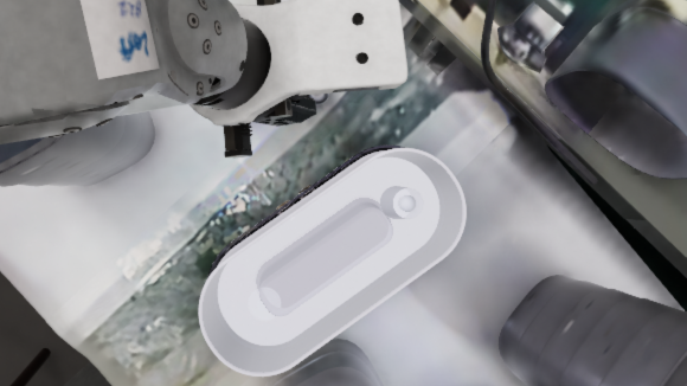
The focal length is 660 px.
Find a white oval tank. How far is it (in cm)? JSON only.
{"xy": [329, 275], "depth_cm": 38.1}
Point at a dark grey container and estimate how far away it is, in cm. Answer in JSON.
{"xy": [584, 361], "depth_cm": 33.2}
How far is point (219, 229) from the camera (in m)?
0.471
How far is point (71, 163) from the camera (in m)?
0.374
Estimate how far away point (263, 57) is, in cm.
32.8
